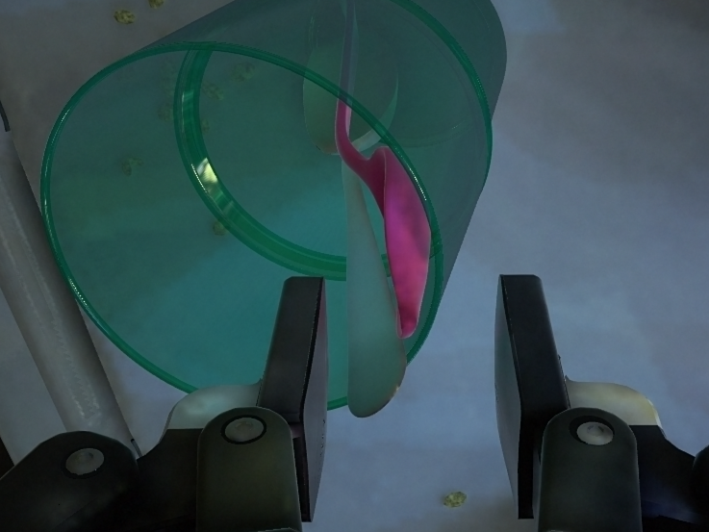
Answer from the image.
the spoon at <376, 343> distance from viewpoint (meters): 0.208
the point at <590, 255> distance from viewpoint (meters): 0.336
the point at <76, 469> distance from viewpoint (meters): 0.122
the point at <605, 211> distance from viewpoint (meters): 0.326
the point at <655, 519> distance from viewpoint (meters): 0.122
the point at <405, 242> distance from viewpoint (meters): 0.187
